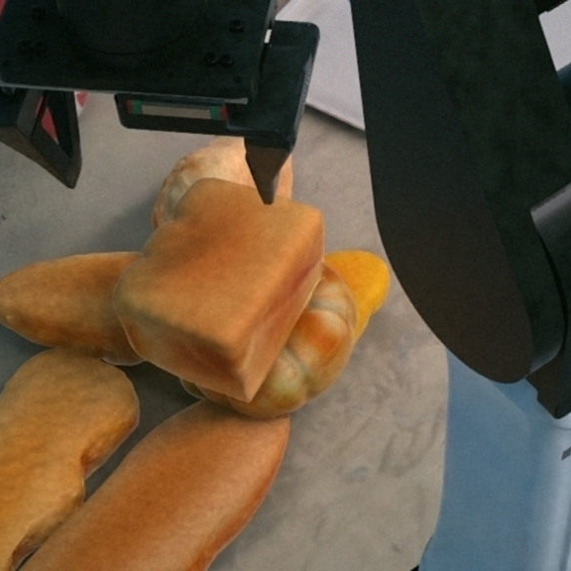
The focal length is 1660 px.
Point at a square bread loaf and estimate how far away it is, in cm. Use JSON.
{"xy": [183, 291], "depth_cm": 76.4}
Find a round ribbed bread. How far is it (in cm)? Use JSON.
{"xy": [322, 330], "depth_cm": 80.6}
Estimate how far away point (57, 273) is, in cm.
87.0
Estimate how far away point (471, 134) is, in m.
0.378
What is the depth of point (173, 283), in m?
0.768
